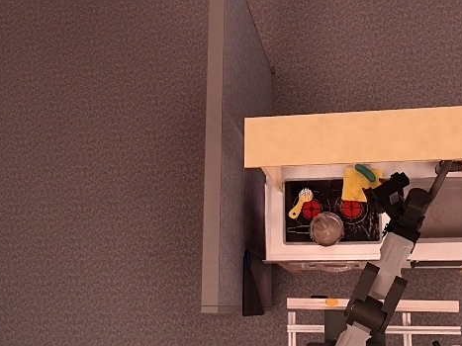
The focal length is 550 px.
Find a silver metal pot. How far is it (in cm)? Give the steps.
Location: (325, 226)
Edge pixels: (311, 239), (323, 211)
Apparent span = √((323 - 311)² + (239 - 211)²) = 30 px
Real span ≈ 8.4 cm
Depth = focal length × real span / apparent span = 550 × 8.4 / 30 = 154.0 cm
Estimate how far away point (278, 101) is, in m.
2.356
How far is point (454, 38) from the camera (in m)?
2.276
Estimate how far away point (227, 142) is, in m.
1.480
